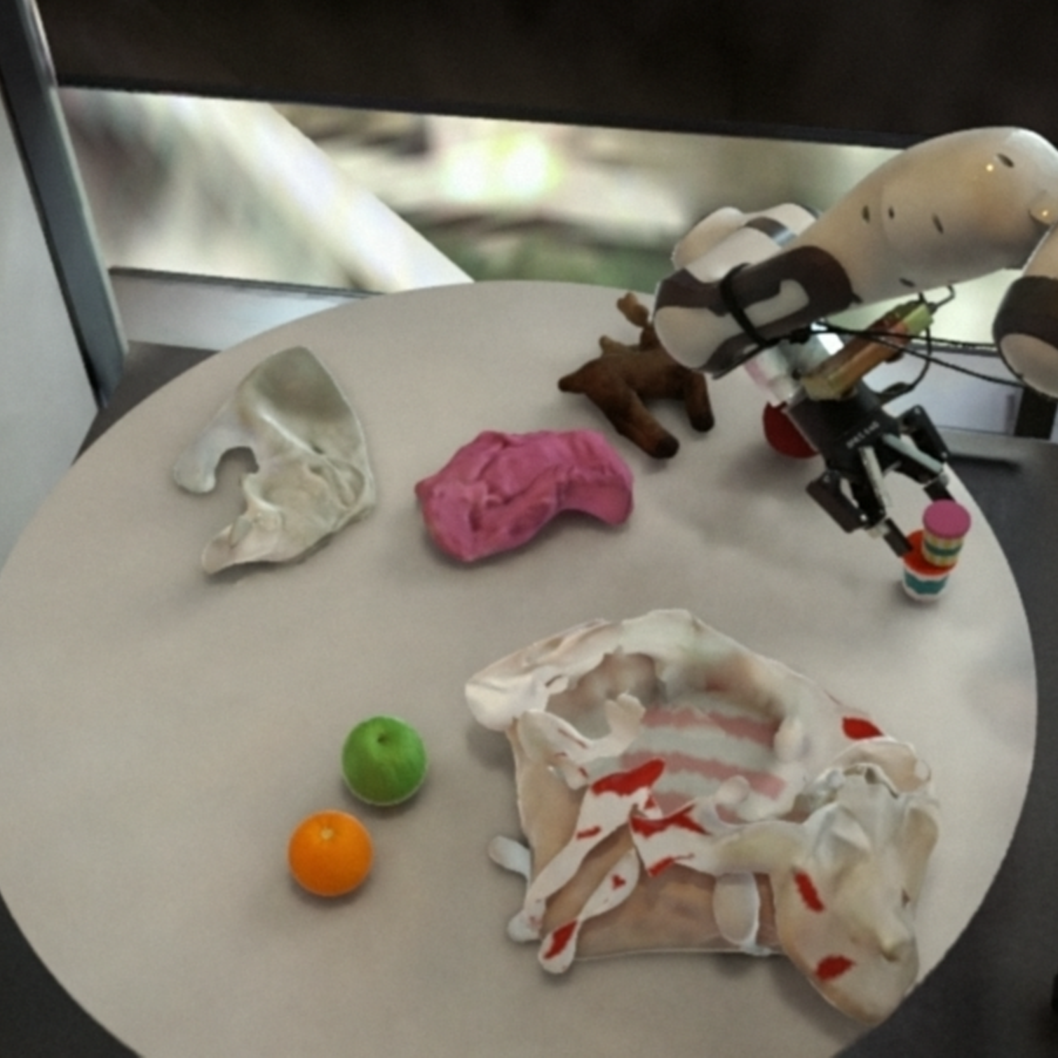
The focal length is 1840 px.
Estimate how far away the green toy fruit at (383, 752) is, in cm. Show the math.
Real size ≈ 7.8 cm
Opposite edges: (383, 715), (383, 805)
Apparent size = 805 - 715 = 90 px
Depth = focal length * real size / apparent size = 1840 * 7.8 / 90 = 159.5 cm
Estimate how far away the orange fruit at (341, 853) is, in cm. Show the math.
Real size ≈ 7.3 cm
Opposite edges: (287, 853), (373, 853)
Apparent size = 373 - 287 = 86 px
Depth = focal length * real size / apparent size = 1840 * 7.3 / 86 = 156.2 cm
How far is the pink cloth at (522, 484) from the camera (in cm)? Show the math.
Real size ≈ 21.0 cm
Opposite edges: (422, 510), (621, 459)
Apparent size = sqrt((621 - 422)^2 + (510 - 459)^2) = 205 px
Depth = focal length * real size / apparent size = 1840 * 21.0 / 205 = 188.5 cm
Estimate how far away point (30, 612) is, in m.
1.853
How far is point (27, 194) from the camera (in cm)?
279.6
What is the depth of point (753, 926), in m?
1.456
